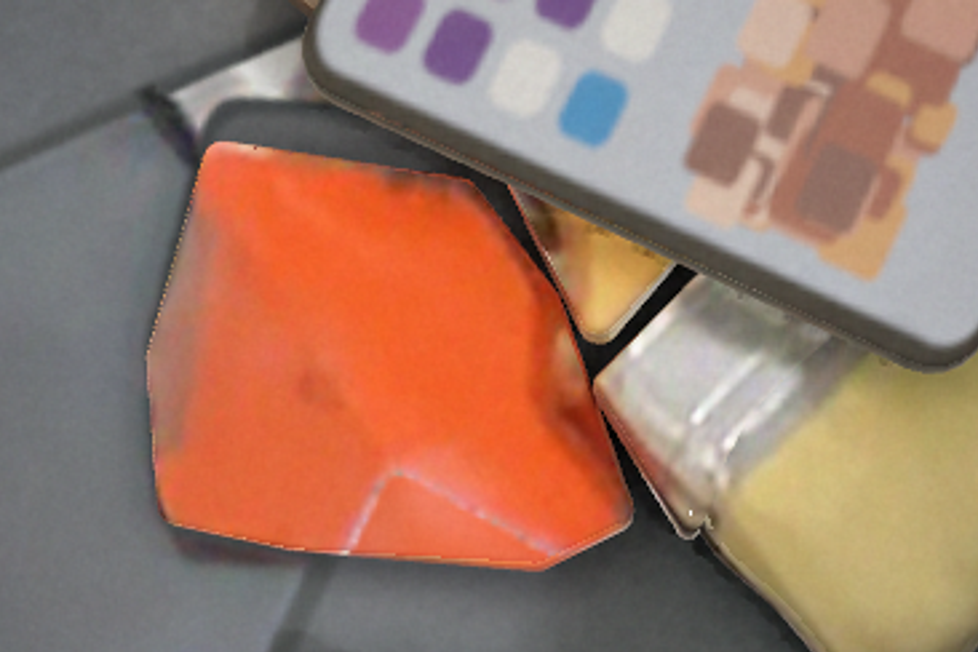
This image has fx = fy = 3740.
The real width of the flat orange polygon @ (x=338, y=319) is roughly 3.4 inches.
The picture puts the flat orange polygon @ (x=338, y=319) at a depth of 28.1 inches.
